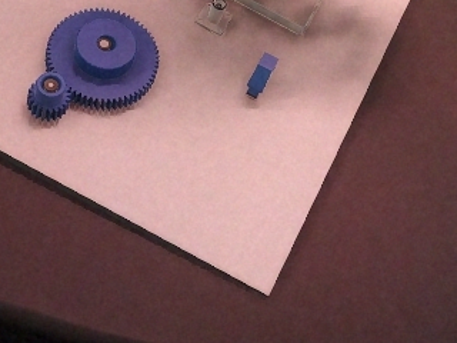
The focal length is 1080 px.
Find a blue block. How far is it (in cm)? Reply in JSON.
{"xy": [260, 82], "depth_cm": 61.3}
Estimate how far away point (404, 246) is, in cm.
60.7
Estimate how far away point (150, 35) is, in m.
0.630
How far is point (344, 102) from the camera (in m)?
0.642
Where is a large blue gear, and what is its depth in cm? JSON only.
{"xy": [102, 85], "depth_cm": 59.1}
